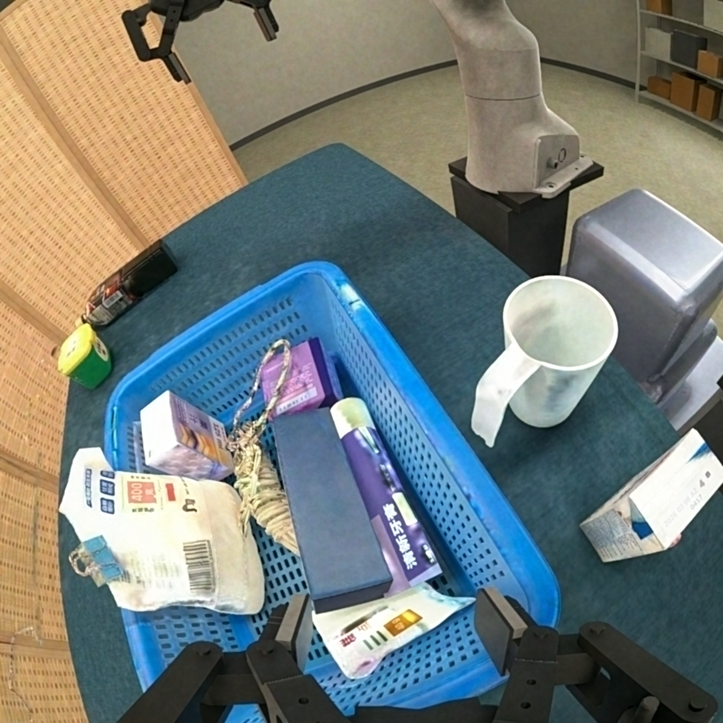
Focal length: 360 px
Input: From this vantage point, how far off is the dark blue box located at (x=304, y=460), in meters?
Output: about 0.264 metres
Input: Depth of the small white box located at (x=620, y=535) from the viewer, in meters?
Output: about 0.169 metres
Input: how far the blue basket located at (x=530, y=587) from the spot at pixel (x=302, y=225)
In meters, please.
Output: about 0.565 metres
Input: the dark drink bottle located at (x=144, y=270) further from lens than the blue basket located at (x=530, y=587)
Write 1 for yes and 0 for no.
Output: 1
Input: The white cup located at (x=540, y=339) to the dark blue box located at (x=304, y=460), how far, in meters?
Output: about 0.216 metres
